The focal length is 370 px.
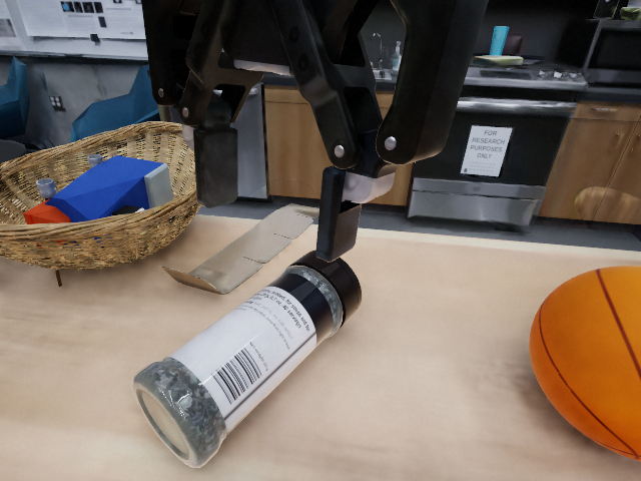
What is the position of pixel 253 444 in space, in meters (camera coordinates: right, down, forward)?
(-0.032, 0.097, 0.178)

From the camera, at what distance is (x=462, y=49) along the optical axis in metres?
0.107

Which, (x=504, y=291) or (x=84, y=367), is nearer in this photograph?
(x=84, y=367)

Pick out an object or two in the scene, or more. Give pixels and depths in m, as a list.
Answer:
- jar (277,321): 0.187 m

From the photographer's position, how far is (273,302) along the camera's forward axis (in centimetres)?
19.4

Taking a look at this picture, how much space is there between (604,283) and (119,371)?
0.826 feet

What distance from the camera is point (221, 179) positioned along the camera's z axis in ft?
0.612

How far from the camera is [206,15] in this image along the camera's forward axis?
136 millimetres

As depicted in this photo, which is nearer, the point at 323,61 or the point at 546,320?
the point at 323,61

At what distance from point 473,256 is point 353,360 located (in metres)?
0.160

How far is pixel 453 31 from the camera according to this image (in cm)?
9.7

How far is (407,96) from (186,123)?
0.106 metres

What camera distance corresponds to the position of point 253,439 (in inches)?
7.10

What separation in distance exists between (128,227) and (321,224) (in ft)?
0.532

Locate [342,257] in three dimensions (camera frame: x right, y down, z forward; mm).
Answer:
(18, 14, 316)

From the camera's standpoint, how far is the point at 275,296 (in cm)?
19.8

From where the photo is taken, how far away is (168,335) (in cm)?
23.7
